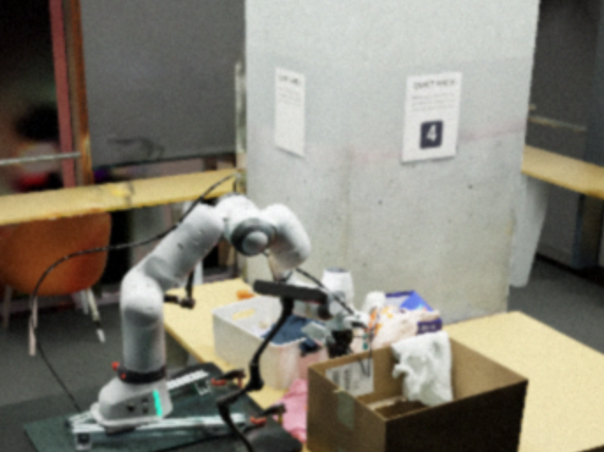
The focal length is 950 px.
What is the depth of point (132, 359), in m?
2.53
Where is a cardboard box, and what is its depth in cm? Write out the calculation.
Position in the image: (372, 422)
Endpoints: (306, 446), (526, 395)
Size in the image = √((526 - 306)² + (446 - 395)²) = 226 px
Physical size ≈ 60.8 cm
Distance = focal length · physical size / size in the image = 950 · 60.8 / 226 = 255.6 cm
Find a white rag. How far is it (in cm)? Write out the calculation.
Position in the image: (430, 356)
Endpoints: (419, 336), (424, 404)
Size in the image = √((424 - 419)² + (404 - 336)²) = 68 px
Physical size ≈ 20.2 cm
Distance = focal length · physical size / size in the image = 950 · 20.2 / 68 = 282.2 cm
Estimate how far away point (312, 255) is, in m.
3.40
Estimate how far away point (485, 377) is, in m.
2.66
